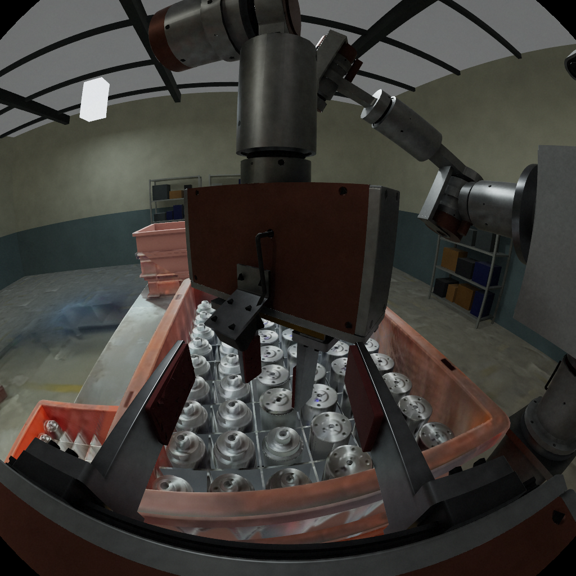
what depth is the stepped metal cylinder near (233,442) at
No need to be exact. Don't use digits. Twenty centimetres
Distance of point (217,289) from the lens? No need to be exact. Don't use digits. Nineteen centimetres
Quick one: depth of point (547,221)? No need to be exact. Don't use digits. Twenty-two centimetres
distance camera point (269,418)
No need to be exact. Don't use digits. Twenty-four centimetres
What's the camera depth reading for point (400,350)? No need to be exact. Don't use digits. Thirty-two centimetres
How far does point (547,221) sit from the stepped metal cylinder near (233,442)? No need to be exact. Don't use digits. Forty-five centimetres
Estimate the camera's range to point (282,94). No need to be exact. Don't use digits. Twelve centimetres
